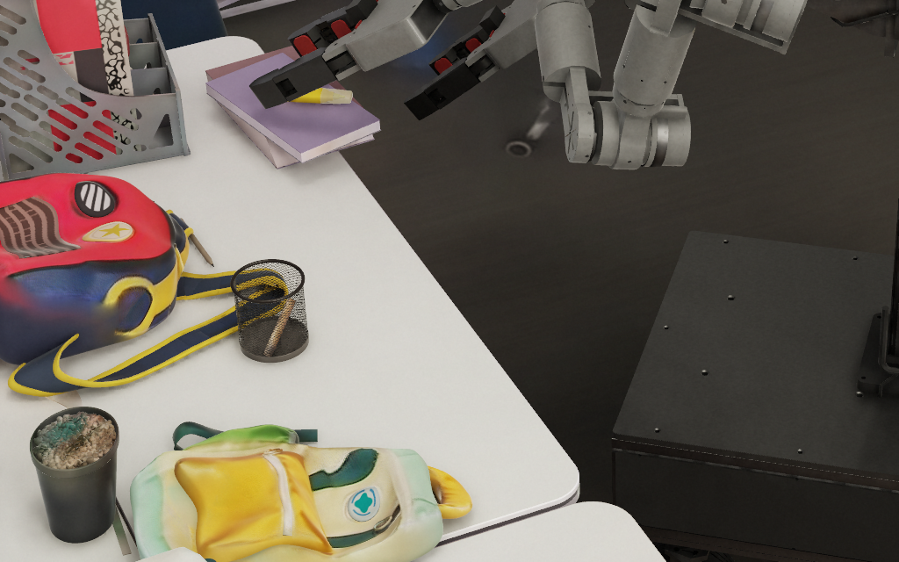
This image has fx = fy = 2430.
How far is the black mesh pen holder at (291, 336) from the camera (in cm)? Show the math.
Real size ≈ 12.9 cm
Edges: (266, 259), (272, 362)
Size in the image = √((272 − 266)² + (362 − 259)²) = 103 px
Depth = focal length × real size ÷ size in the image = 2430 × 12.9 ÷ 103 = 304.3 cm
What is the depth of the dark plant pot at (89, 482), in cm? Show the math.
Real size ≈ 15.5 cm
Edges: (74, 407), (74, 543)
Size in the image = 543 − 407 = 136 px
Depth = focal length × real size ÷ size in the image = 2430 × 15.5 ÷ 136 = 276.9 cm
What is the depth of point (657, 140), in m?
2.938
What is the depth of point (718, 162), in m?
4.640
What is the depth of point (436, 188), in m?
4.613
